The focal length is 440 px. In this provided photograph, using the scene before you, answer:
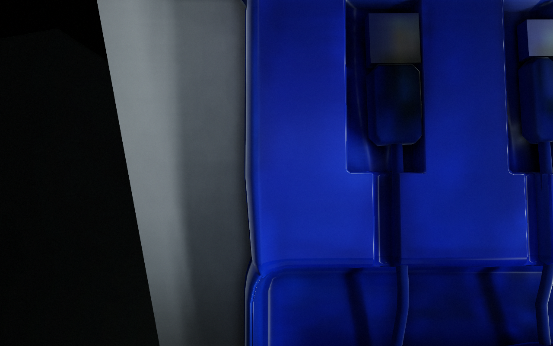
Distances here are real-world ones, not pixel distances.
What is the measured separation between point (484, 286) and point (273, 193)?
0.06 meters

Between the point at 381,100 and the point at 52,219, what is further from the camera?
the point at 52,219

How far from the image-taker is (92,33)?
86.8 cm

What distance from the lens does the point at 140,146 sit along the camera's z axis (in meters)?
0.12

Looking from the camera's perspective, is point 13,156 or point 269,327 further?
point 13,156

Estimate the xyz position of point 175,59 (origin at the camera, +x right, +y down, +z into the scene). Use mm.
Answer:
(-27, -31, 119)

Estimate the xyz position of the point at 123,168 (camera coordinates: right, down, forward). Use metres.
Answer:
(-0.209, -0.006, 0.602)

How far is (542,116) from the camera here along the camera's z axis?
104 mm

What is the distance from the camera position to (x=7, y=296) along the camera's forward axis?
582mm

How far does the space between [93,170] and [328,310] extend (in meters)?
0.55

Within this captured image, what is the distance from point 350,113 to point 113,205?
0.55 meters

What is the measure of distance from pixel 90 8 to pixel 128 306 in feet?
1.98

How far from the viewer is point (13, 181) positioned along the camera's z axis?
59.4cm

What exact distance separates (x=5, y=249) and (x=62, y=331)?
0.13 metres

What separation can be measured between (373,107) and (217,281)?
5.9cm

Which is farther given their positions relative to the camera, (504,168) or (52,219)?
(52,219)

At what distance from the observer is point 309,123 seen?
3.99 inches

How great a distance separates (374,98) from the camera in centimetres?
10.3

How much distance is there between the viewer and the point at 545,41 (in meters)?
0.11

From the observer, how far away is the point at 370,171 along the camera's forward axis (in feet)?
0.35

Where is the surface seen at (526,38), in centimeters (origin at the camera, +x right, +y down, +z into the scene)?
(6.0, -3.2, 10.6)
